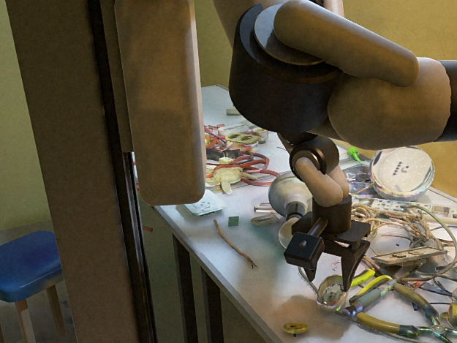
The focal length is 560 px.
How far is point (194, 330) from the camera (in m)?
1.54
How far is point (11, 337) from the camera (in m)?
2.03
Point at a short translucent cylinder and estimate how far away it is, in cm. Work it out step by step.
Pixel: (329, 289)
Edges: (319, 286), (345, 300)
Apparent span = √((345 - 319)² + (300 - 286)²) = 30 px
True span ≈ 4.5 cm
Distance = focal length × true span / apparent span = 560 × 4.5 / 30 = 84.0 cm
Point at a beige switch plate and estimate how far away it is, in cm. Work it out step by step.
Pixel: (408, 257)
Edges: (382, 262), (447, 250)
Apparent span = √((447 - 382)² + (262 - 250)²) = 66 px
True span ≈ 11.5 cm
Distance = focal length × true span / apparent span = 560 × 11.5 / 66 = 97.6 cm
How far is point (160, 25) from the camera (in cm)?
68.9
